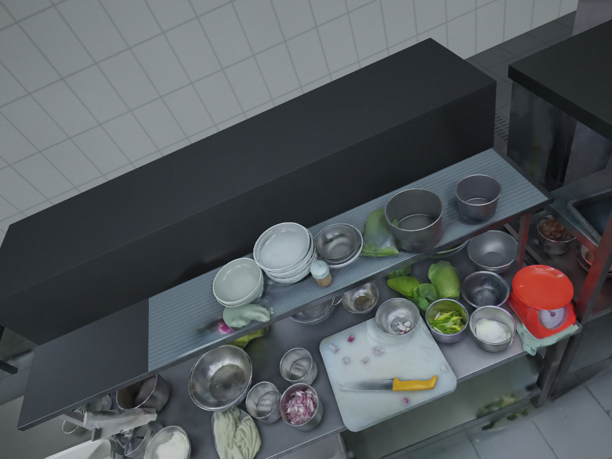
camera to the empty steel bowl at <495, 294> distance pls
roughly 4.7 feet
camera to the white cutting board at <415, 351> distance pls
roughly 4.5 feet
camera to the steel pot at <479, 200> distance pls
roughly 4.0 feet
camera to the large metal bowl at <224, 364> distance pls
roughly 5.1 feet
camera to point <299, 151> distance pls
roughly 7.9 feet
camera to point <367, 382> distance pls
roughly 4.4 feet
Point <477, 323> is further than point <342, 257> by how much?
roughly 0.7 feet
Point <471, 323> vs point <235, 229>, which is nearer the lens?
point <471, 323>
